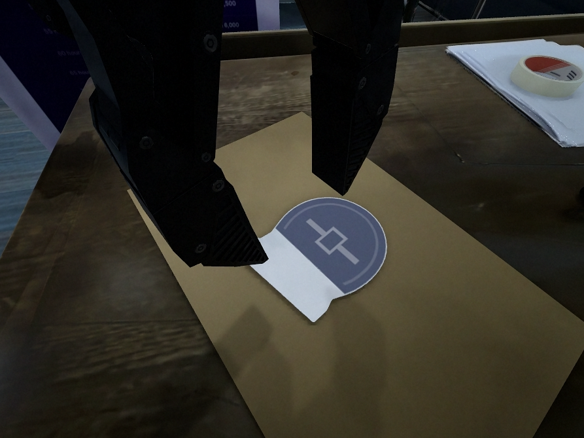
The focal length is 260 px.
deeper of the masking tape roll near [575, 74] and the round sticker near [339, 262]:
the masking tape roll
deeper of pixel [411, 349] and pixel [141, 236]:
pixel [141, 236]
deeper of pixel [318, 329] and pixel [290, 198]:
pixel [290, 198]
